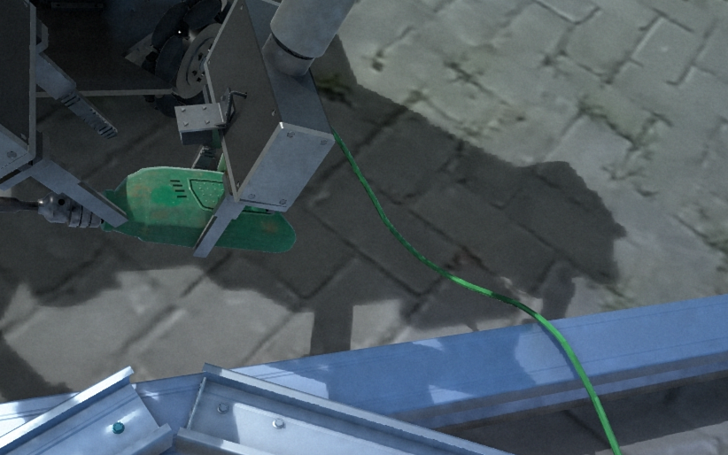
what is distance between the spot at (607, 390) and the green drill cord located at (615, 445)
Use cm.
=> 17.9 cm
Distance from camera to the spot at (607, 390) minus distance to the green drill cord located at (615, 445): what is it, in cm?
=> 17.2 cm
Estimate the camera's range to the spot at (211, 180). Use cm.
=> 60.9 cm
